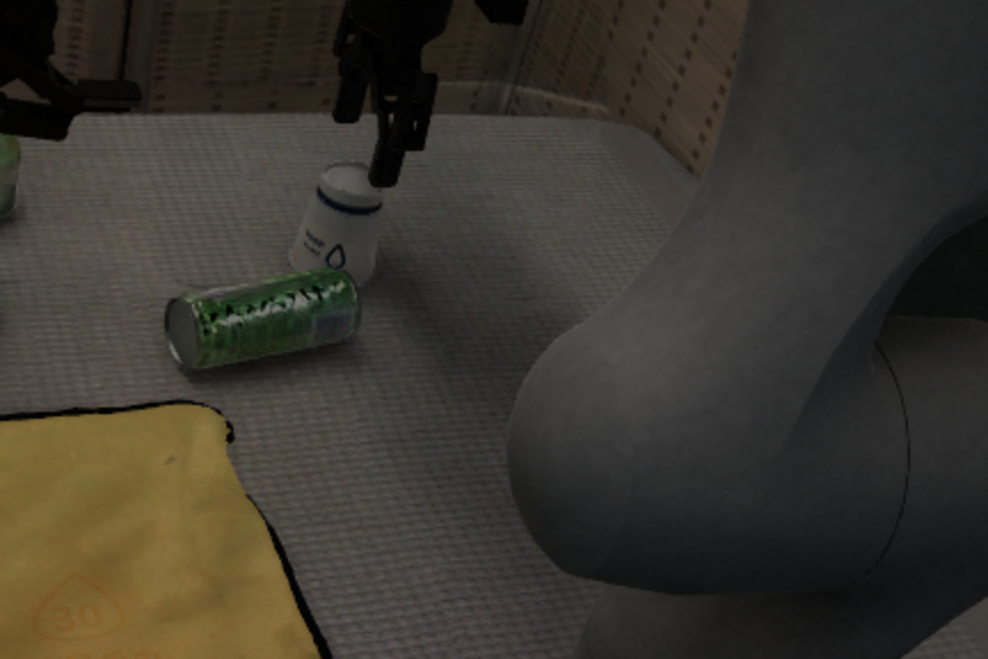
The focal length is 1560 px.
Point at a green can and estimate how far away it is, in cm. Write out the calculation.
Position in the image: (218, 319)
Opposite edges: (164, 335), (361, 299)
Apparent span = sqrt((361 - 164)^2 + (335 - 299)^2) = 200 px
Real span ≈ 14.9 cm
Distance = focal length * real span / apparent span = 1560 * 14.9 / 200 = 116.2 cm
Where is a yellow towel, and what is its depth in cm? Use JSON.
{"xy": [90, 589], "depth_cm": 95.1}
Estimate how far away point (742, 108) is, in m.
0.570
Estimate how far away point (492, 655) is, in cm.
97.9
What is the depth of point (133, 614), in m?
0.943
